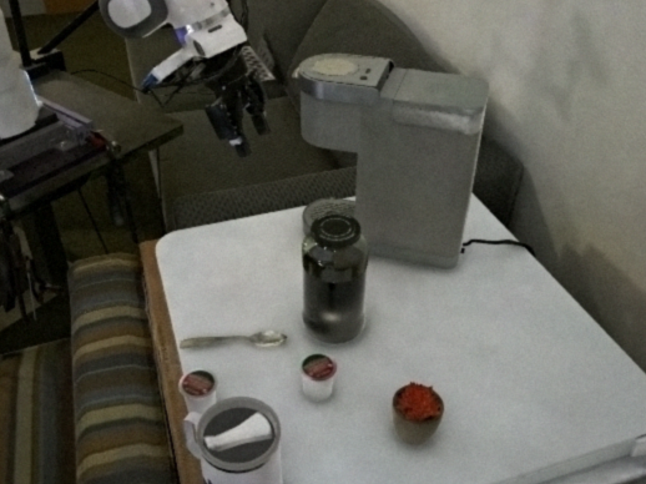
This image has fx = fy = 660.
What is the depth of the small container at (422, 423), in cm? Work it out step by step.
Actual span ≈ 7.3 cm
Edge pixels: (417, 384), (417, 445)
Apparent span = 445 − 384 = 61 px
Depth = focal length × actual span ÷ apparent span = 660 × 7.3 ÷ 61 = 79.0 cm
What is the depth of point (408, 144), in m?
0.961
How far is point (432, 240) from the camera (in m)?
1.045
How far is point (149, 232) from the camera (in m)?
2.304
